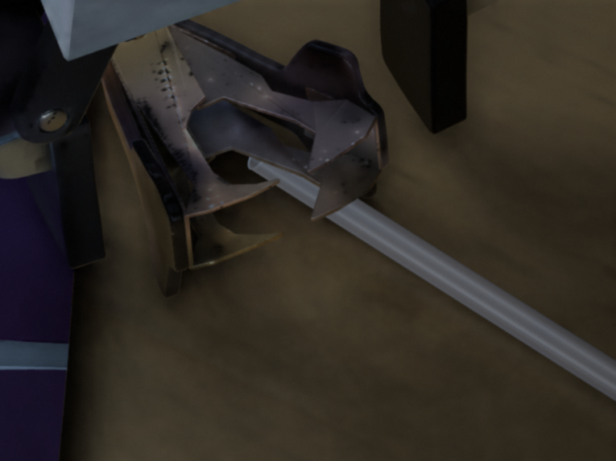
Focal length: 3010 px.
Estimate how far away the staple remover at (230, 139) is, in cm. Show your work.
True span ≈ 4.3 cm
Endpoints: (132, 174), (367, 91)
Span in the image = √((367 - 132)² + (174 - 91)²) = 249 px
Depth = focal length × true span / span in the image = 3010 × 4.3 / 249 = 52.0 cm
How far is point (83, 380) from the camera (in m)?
0.518
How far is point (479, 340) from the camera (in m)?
0.521
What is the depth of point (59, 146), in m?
0.494
